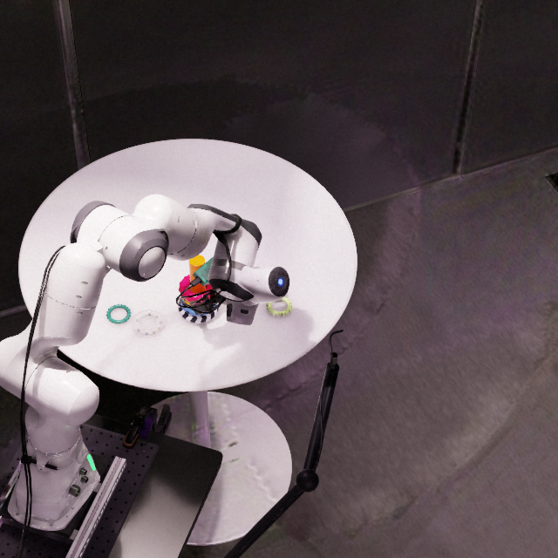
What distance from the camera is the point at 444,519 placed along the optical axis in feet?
12.757

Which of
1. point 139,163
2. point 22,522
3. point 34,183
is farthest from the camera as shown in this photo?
point 34,183

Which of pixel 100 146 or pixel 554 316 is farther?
pixel 554 316

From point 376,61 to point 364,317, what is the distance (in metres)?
0.950

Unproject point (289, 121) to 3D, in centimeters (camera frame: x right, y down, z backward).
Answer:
(3.7, -57.4, -429.9)

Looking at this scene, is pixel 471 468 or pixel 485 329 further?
pixel 485 329

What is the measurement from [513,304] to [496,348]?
0.229 metres

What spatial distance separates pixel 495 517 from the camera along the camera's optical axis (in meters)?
3.897

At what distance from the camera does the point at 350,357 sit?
14.165ft

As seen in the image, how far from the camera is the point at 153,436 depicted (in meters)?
2.783

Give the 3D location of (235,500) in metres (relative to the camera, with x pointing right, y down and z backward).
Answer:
(-0.143, 0.734, -3.898)

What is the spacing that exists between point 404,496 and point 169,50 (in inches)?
65.67

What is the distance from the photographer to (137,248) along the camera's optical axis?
2.288 metres

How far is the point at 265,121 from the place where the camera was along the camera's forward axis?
13.945 ft

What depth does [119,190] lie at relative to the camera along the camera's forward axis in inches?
131.14

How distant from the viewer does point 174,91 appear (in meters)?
3.977

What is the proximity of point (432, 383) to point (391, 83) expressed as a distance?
1116 millimetres
